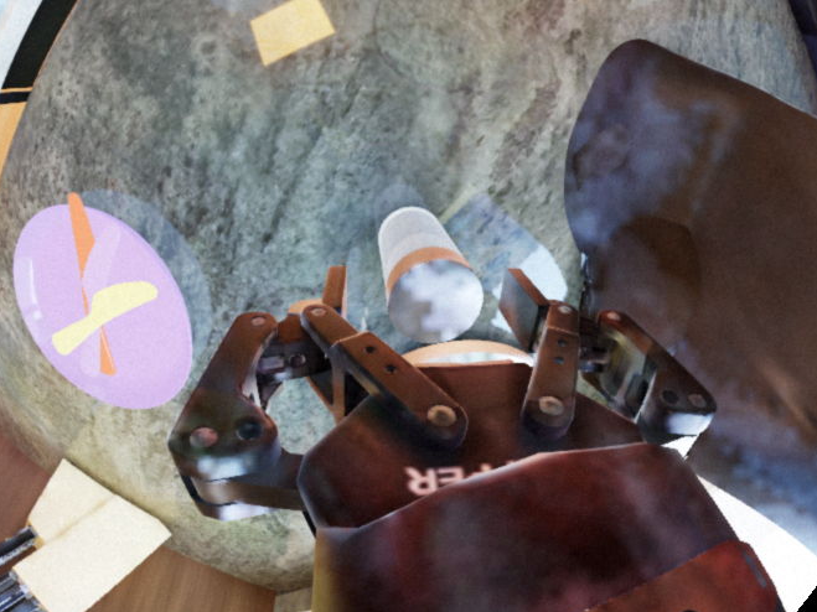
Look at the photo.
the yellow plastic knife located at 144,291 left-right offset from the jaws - 0.17 m left
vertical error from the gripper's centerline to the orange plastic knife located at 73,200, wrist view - 0.04 m up
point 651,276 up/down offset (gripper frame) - 0.02 m down
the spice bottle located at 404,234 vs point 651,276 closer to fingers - the spice bottle located at 404,234
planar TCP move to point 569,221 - 0.12 m right / 0.01 m up
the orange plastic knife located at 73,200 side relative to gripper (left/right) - left
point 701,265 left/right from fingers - 0.22 m right
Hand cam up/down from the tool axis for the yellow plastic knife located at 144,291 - down
